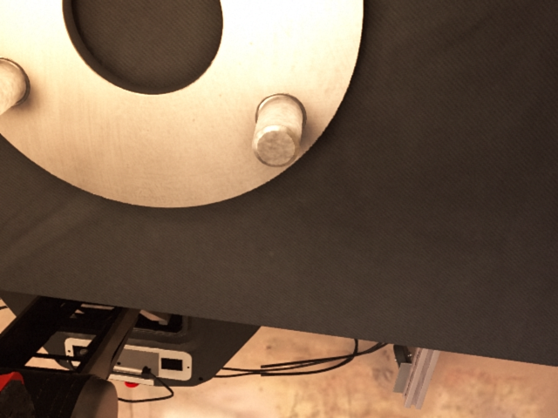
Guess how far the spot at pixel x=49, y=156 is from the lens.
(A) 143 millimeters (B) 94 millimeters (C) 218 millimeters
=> C
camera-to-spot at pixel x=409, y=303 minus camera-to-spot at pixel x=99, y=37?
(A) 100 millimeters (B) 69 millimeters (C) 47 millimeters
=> C
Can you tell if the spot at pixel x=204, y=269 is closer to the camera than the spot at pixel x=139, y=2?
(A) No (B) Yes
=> A
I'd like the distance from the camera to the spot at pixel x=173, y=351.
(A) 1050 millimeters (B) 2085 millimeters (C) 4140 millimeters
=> A
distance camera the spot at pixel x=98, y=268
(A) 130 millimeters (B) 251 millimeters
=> B
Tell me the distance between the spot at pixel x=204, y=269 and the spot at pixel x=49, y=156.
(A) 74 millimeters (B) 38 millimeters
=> A
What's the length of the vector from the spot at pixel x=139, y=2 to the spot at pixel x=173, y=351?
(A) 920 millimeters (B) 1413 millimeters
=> A
